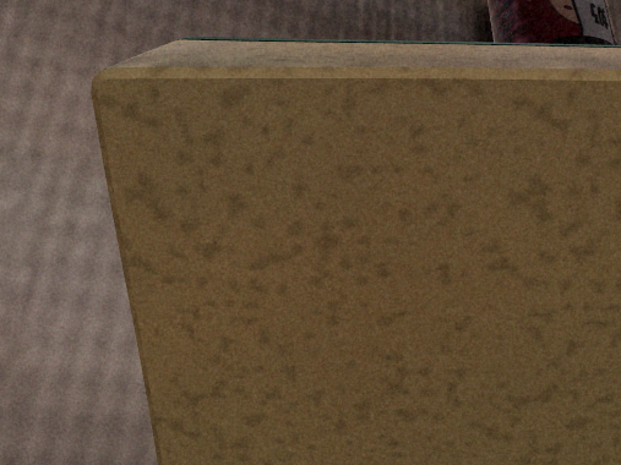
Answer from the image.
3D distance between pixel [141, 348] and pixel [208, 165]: 1 in
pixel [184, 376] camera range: 3 in
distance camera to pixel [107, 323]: 8 in
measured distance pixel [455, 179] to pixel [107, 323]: 6 in
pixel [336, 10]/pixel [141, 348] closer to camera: pixel [141, 348]
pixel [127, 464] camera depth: 7 in
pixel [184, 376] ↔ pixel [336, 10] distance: 9 in
